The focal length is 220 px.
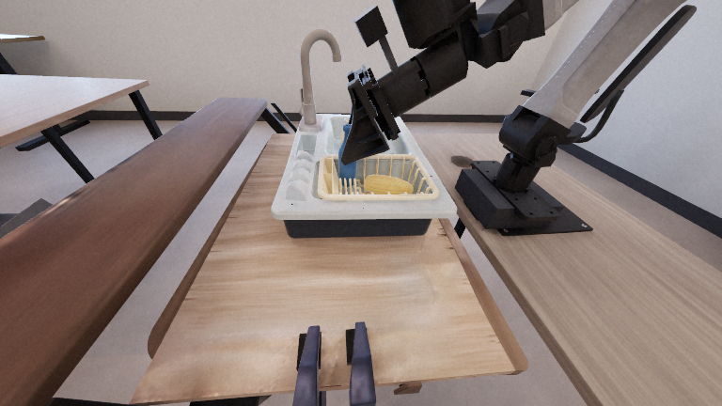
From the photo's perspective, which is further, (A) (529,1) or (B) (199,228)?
(B) (199,228)

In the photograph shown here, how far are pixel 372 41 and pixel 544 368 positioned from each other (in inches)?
47.89

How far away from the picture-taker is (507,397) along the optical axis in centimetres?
77.5

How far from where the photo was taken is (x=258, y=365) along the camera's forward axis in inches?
9.18

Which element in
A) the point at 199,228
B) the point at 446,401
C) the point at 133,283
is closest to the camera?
the point at 133,283

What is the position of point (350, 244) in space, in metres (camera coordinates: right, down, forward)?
(-0.018, 0.068, 0.364)

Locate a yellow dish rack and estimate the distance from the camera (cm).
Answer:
(327, 184), 37.2 cm

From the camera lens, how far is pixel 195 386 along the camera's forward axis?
0.713 ft

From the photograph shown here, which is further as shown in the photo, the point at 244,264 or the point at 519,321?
the point at 519,321

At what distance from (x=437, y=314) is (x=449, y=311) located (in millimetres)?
17

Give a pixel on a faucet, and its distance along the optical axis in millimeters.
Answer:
(309, 106), 481 millimeters

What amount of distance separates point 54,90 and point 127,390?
1235 mm

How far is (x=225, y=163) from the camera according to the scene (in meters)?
0.380

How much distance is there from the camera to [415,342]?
25.8cm

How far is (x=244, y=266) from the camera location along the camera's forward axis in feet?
1.058

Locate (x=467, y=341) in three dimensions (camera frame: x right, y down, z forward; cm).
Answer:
(12.5, 16.2, 26.1)

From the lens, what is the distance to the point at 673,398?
0.252 metres

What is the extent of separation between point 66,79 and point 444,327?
1.901 meters

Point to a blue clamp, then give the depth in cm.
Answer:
(310,362), 20.1 cm

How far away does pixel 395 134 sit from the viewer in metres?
0.315
